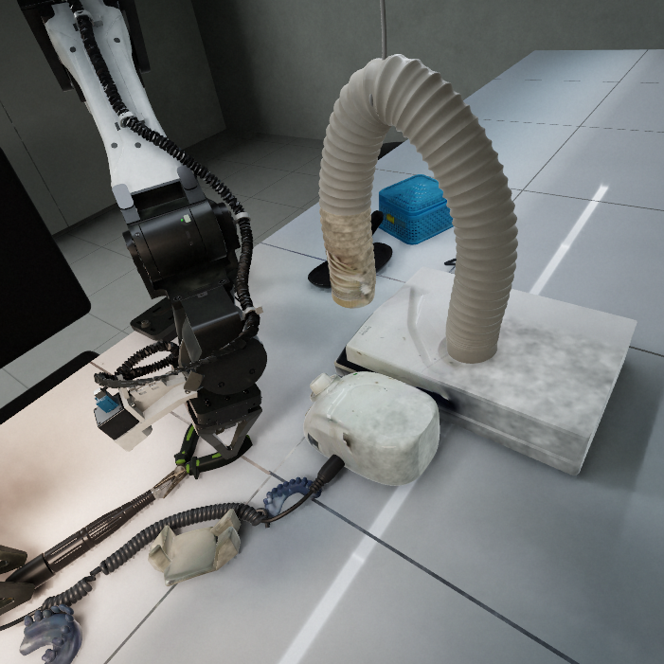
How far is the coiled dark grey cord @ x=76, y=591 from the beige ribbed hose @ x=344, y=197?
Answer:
45.1 centimetres
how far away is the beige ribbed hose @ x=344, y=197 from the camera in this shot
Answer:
48.8 centimetres
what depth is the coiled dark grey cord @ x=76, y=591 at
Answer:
45.0 centimetres
